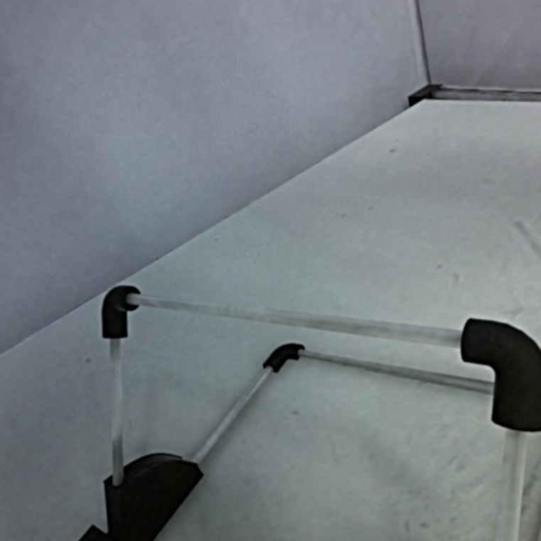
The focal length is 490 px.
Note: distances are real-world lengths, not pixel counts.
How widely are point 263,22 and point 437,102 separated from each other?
211 millimetres

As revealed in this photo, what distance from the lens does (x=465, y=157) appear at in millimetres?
438

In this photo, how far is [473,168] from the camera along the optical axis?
1.366ft

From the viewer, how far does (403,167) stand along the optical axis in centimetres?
46.3

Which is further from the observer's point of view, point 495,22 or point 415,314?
point 495,22

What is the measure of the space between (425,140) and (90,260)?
0.355 m

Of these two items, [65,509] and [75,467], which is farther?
[75,467]

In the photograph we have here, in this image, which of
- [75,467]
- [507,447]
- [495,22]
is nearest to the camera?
[507,447]

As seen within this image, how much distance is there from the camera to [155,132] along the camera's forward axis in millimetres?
488

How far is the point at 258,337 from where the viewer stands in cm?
32.4

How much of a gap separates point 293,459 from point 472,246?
7.40 inches

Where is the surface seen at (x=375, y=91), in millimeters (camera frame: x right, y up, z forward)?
(125, 211, 605)

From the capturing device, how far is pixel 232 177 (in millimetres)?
544

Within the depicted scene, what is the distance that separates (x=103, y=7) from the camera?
1.423 feet

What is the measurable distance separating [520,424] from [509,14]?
1.725 ft

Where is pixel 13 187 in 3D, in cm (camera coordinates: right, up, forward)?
(-23.4, 7.5, 43.8)

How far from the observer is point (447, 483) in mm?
201

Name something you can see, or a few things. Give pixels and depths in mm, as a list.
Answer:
- easel (157, 497): 218 mm
